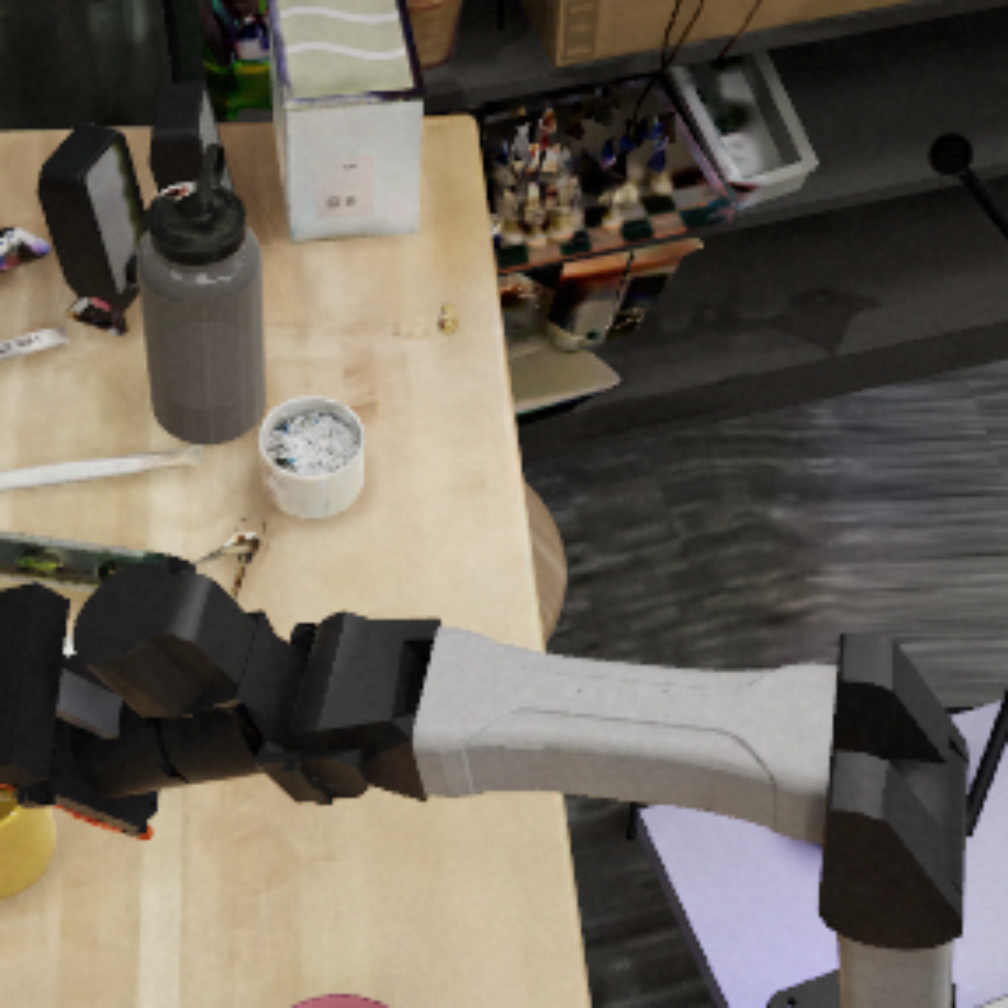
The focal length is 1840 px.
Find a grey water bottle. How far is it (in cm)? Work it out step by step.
Position in the image: (194, 327)
Opposite edges: (144, 339), (265, 334)
Apparent size = √((265 - 144)² + (339 - 334)²) = 121 px
Actual size ≈ 9.0 cm
Distance = focal length × actual size / apparent size = 1840 × 9.0 / 121 = 136.9 cm
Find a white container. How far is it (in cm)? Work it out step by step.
Position in the image: (316, 477)
Opposite edges: (311, 396), (311, 517)
Apparent size = 517 - 396 = 121 px
Actual size ≈ 9.4 cm
Distance = focal length × actual size / apparent size = 1840 × 9.4 / 121 = 142.9 cm
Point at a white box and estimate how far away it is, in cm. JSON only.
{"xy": [365, 152], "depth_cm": 150.1}
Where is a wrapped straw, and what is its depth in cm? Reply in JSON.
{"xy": [61, 337], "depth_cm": 150.0}
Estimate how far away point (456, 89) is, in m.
2.09
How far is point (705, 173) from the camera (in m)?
2.44
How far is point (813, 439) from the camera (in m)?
2.70
